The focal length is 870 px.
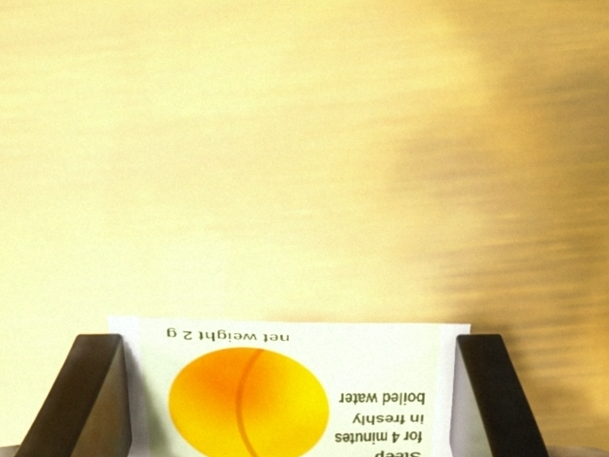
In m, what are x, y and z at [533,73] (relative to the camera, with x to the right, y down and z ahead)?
(0.064, -0.043, 0.242)

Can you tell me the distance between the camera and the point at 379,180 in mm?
237

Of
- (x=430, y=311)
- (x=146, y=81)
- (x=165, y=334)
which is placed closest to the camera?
(x=165, y=334)

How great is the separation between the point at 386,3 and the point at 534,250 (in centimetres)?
8.3

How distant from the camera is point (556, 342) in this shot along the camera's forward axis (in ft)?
0.73

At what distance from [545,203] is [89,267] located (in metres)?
0.12

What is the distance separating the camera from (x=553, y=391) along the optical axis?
0.722 feet

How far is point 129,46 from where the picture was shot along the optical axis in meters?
0.25

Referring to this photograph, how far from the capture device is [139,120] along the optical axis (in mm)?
246

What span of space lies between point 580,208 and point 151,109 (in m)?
0.12

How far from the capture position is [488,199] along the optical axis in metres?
0.23

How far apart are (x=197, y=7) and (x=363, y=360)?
14.9 centimetres

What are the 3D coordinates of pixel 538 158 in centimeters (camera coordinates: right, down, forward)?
(6.4, -1.9, 23.6)

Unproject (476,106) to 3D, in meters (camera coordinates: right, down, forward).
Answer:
(0.048, -0.034, 0.241)

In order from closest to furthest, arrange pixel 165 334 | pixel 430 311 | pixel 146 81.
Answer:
pixel 165 334
pixel 430 311
pixel 146 81

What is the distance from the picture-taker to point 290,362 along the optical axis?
139 millimetres

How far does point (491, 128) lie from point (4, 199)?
13.6 cm

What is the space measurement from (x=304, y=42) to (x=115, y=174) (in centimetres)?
6.5

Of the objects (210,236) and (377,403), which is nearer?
(377,403)

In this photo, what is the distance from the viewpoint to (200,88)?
248 mm

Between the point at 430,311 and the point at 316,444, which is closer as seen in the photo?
the point at 316,444

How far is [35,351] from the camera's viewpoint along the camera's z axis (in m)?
0.23

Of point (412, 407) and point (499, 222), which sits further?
point (499, 222)
